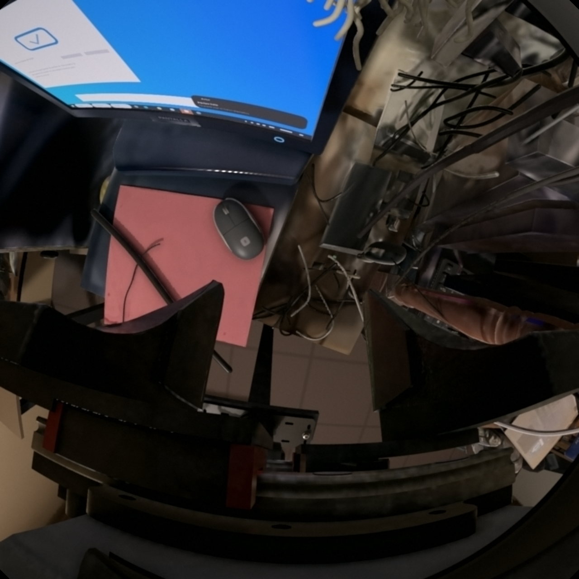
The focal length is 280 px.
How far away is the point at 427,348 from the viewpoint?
0.251 ft

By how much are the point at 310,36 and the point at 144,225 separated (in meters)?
0.364

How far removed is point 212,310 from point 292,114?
0.235 meters

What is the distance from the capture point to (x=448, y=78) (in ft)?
1.116

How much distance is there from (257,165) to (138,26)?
0.246 metres

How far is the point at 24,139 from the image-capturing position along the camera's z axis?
9.30 inches

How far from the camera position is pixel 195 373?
111 mm

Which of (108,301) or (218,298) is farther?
(108,301)

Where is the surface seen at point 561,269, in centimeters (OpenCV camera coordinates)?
(38.8, -2.9, 26.1)

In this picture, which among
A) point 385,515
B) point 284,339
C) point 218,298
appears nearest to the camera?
point 385,515

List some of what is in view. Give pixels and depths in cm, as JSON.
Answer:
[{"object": "dark grey mouse", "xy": [230, 225], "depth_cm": 36.8}, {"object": "long dark bar", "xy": [105, 224], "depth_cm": 37.6}]

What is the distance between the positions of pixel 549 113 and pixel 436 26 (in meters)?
0.329

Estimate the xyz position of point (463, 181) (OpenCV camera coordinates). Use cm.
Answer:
(26.4, -16.3, 34.1)

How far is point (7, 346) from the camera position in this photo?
30 millimetres

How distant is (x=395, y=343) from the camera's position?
0.098m

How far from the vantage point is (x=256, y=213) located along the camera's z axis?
39.8cm

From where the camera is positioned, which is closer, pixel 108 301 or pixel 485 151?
pixel 485 151

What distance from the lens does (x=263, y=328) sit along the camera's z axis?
3.289ft
